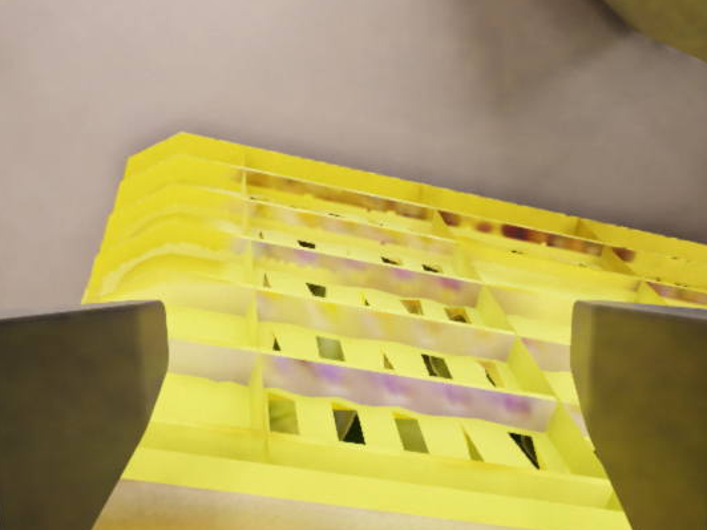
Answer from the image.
[INFO] farther of the point at (287, 493) and the point at (516, 97): the point at (516, 97)
[INFO] the point at (516, 97) distance from the point at (403, 514): 29 centimeters
[INFO] range to the point at (231, 405): 24 centimeters
